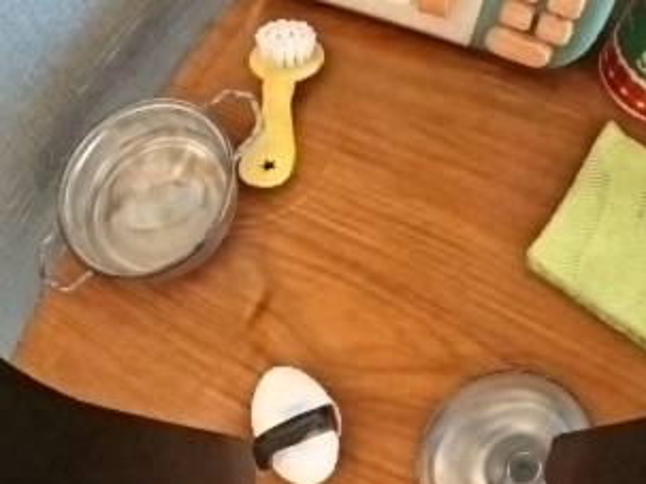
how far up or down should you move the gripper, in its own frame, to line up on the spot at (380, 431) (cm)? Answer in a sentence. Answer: The gripper's vertical error to the spot at (380, 431), expressed in its own frame, is 8.7 centimeters down.
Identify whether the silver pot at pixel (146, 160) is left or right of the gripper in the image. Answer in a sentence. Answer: Relative to my fingers, the silver pot at pixel (146, 160) is on my left.
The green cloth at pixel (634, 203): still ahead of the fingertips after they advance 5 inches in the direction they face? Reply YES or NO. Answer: YES
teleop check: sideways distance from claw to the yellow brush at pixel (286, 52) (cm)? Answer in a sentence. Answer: The left-right offset of the yellow brush at pixel (286, 52) with respect to the end effector is 5.2 centimeters left.
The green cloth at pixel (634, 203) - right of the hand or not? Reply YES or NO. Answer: YES
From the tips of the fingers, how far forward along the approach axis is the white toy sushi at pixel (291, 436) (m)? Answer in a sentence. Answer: In the pointing direction, the distance still to close between the jaws and the white toy sushi at pixel (291, 436) is 0.086 meters.
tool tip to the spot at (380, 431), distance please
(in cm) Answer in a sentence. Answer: The distance separating the spot at (380, 431) from the fingertips is 14.5 centimeters.
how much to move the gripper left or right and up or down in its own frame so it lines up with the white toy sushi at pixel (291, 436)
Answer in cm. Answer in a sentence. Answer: Aligning the claw with the white toy sushi at pixel (291, 436) in the end effector's frame takes 4.0 centimeters left and 6.5 centimeters down.
